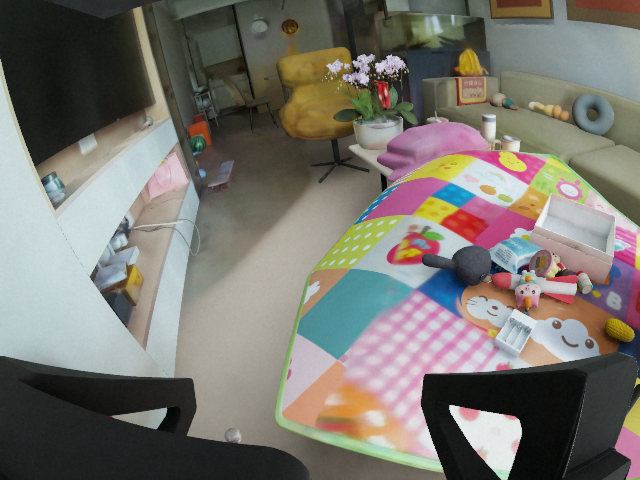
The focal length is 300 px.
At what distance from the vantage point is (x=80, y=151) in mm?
990

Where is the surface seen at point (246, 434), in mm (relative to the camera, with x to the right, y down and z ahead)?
(-234, 619, 815)

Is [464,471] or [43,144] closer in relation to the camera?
[464,471]

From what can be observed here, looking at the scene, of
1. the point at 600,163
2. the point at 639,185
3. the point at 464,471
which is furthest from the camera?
the point at 600,163

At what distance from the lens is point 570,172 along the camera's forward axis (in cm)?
79.0

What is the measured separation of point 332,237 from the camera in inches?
64.94

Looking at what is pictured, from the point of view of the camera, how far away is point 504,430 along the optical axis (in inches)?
11.56

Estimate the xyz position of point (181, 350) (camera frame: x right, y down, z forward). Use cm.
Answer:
(-58.7, 46.8, 114.3)

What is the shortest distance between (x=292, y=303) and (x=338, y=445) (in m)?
0.94

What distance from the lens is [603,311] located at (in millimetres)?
381

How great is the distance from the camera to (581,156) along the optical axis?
1069 mm

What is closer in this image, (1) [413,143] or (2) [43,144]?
(2) [43,144]

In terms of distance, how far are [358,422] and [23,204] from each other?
32.36 inches

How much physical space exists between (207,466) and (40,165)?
3.934ft

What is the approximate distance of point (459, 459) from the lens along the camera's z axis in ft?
0.23

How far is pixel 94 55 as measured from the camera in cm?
95.3

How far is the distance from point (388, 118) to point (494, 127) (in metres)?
0.52
